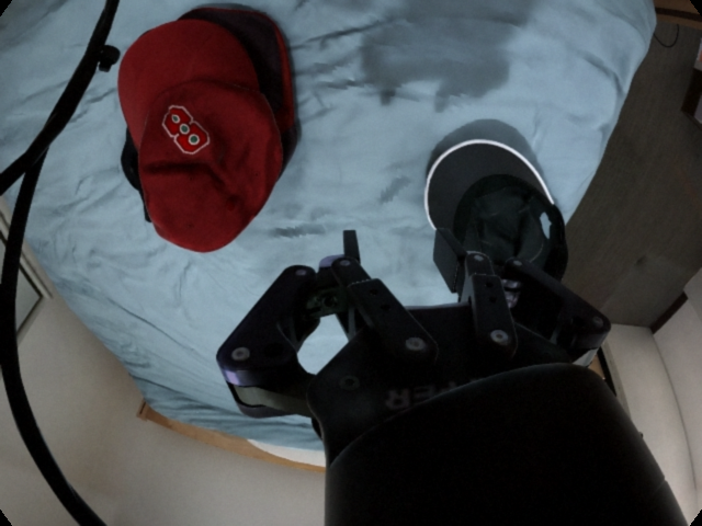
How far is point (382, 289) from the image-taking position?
0.321ft

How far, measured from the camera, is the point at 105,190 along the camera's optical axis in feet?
1.400

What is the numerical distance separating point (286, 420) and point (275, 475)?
682 mm

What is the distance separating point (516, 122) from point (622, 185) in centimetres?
138.0

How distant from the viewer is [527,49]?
214mm

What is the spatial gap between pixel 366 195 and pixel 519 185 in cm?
19.7

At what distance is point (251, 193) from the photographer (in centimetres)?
30.1

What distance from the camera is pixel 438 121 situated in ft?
0.960

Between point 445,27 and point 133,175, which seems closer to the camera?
point 445,27

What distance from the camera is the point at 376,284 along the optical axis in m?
0.101

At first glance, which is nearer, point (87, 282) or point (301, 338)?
point (301, 338)

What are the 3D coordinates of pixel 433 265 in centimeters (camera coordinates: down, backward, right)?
(0.4, -44.5, 12.8)

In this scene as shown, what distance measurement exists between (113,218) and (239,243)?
1.082ft

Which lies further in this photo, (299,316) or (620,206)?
(620,206)

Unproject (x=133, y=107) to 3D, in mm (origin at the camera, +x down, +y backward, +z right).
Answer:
(-152, -206, -214)

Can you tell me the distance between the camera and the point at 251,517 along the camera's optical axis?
121.0cm

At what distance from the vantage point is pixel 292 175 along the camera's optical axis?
1.213ft
